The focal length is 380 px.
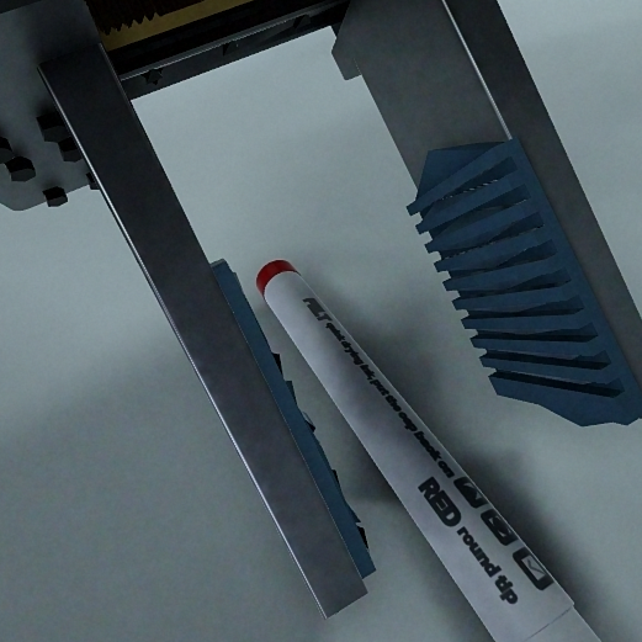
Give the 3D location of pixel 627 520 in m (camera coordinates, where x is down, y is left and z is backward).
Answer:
(0.033, -0.051, -0.074)

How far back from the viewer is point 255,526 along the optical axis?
0.078 m

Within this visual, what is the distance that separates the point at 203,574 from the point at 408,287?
8.8cm

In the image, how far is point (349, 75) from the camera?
3.09 inches

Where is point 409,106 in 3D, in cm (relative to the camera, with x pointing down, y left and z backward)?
(-3.7, -1.4, -6.6)

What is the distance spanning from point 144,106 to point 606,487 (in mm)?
370

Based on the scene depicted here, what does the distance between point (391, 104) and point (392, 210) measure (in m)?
0.077

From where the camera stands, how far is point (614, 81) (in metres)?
0.187

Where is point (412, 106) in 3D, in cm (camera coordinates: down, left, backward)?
(-3.6, -1.5, -6.5)

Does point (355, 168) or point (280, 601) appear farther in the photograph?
point (355, 168)

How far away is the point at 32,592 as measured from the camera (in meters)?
0.074

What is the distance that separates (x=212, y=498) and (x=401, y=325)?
0.209 feet

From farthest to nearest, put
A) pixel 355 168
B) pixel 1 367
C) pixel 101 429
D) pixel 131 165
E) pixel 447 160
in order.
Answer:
pixel 355 168 > pixel 1 367 > pixel 101 429 > pixel 447 160 > pixel 131 165

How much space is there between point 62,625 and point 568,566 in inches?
3.59

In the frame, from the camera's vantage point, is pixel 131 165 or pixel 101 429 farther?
pixel 101 429

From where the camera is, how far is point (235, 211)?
0.532 feet

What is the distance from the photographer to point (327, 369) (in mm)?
88

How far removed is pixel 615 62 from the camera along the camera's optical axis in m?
0.201

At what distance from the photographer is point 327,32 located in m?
0.358

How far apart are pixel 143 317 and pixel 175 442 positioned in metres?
0.052

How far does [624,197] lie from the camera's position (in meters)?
0.131

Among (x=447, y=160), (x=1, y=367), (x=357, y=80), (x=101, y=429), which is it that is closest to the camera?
(x=447, y=160)

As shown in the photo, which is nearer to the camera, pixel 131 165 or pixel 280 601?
pixel 131 165
